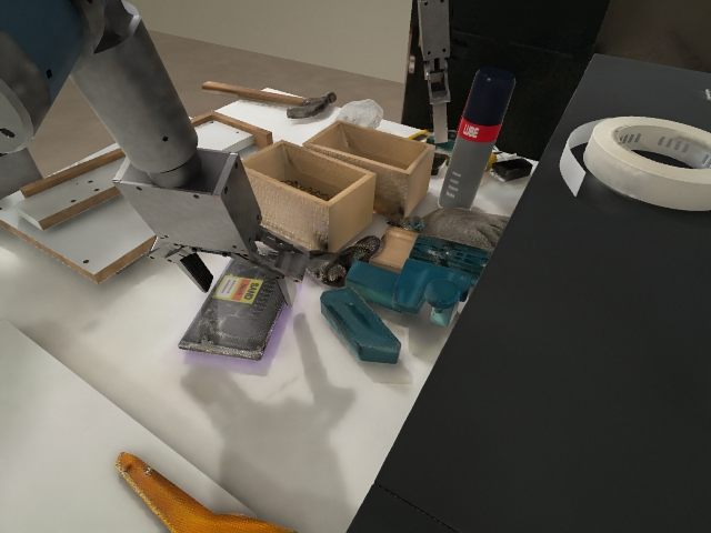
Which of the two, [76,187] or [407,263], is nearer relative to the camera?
[407,263]

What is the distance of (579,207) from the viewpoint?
0.320 metres

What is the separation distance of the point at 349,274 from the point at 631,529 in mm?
369

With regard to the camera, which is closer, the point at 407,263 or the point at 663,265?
the point at 663,265

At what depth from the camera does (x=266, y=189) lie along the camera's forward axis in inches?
22.02

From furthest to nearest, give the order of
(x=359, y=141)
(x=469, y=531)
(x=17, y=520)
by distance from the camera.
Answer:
(x=359, y=141), (x=17, y=520), (x=469, y=531)

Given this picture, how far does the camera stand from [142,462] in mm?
335

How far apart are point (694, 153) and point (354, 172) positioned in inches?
14.28

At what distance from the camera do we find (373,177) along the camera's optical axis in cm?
57.0

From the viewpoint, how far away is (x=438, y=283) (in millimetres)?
438

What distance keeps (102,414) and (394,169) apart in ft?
1.415

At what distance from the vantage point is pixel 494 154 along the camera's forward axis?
76.1cm

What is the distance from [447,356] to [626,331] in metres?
0.101

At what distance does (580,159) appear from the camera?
37.7 centimetres

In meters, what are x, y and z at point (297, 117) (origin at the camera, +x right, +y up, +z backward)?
(-0.119, 0.306, -0.877)

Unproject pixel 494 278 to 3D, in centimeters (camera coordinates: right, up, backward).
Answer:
(8.4, -0.7, -25.8)

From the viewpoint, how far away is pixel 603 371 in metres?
0.210
